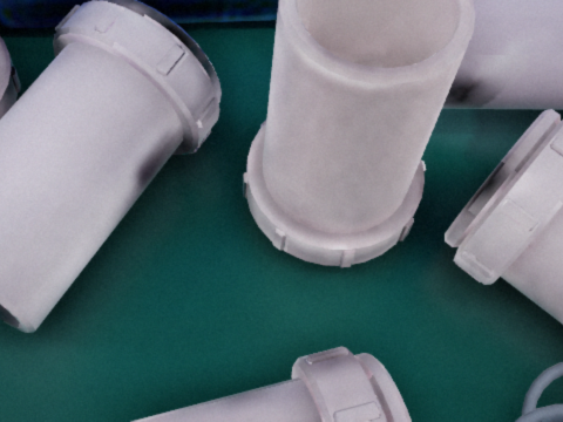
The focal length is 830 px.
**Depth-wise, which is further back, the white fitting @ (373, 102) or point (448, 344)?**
I think point (448, 344).

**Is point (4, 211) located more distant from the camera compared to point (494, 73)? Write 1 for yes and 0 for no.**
0

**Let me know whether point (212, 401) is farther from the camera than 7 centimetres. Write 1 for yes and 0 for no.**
1

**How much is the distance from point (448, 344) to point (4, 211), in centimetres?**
Around 7.3 centimetres, point to point.

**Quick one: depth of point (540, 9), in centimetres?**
Roughly 13.9 centimetres from the viewpoint.

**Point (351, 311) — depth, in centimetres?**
Point (351, 311) sits about 13.9 centimetres away.

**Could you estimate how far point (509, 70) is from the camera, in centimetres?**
Roughly 14.1 centimetres.

